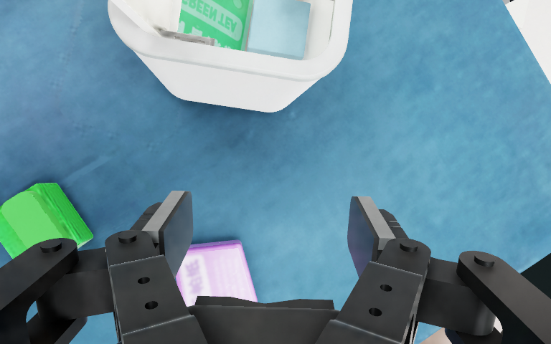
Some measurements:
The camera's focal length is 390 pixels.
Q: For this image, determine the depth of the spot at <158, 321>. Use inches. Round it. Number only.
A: 3
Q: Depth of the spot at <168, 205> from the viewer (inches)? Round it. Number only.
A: 5
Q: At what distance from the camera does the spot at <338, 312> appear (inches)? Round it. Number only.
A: 3
